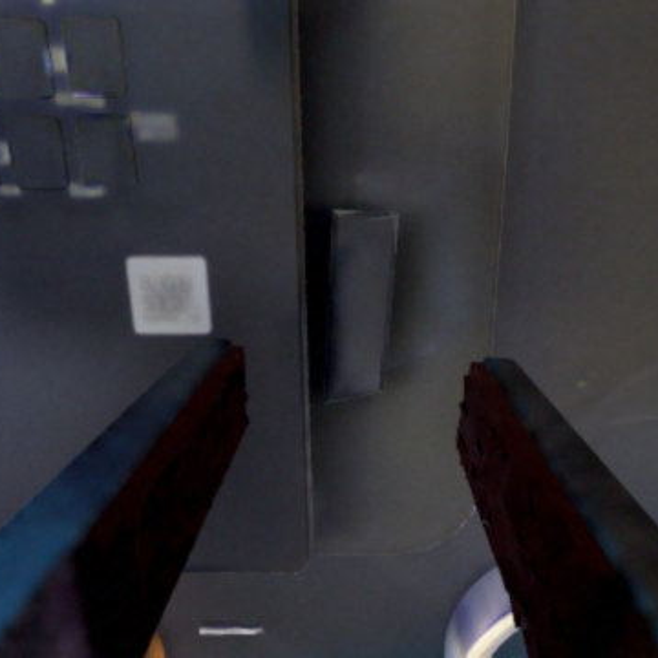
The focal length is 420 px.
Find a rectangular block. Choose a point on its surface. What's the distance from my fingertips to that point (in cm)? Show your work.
Where the fingertips would meet: at (354, 396), depth ~ 7.3 cm
Rectangular block: at (368, 258), depth ~ 10.5 cm
Forward = object depth - fingertip depth = 10.5 - 7.3 = 3.2 cm
Right of the fingertips ~ 0.4 cm
Down from the fingertips ~ -2.9 cm
Distance = sqrt(forward**2 + right**2 + down**2) = sqrt(3.2**2 + 0.4**2 + (-2.9)**2) = 4.3 cm
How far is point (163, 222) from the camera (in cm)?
9.7
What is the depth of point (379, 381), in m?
0.11
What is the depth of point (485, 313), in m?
0.12
